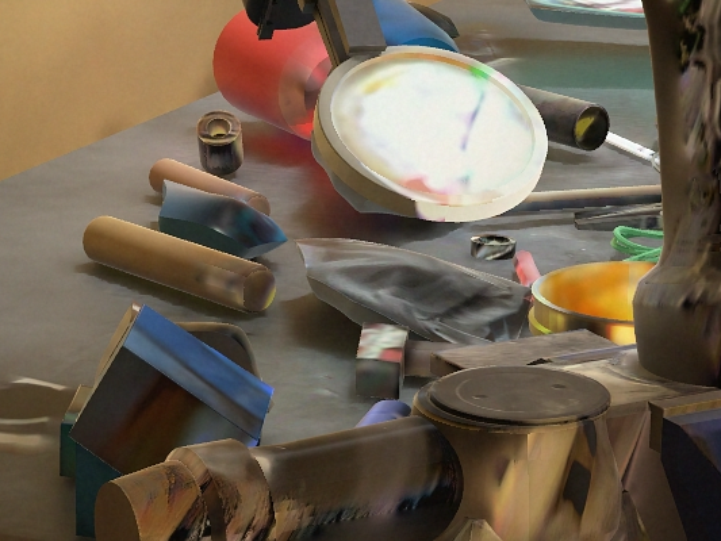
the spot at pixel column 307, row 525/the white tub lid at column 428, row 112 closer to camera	spot at pixel column 307, row 525
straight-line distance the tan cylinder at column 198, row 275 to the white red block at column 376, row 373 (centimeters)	20
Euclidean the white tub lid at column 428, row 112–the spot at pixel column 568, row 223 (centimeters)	54
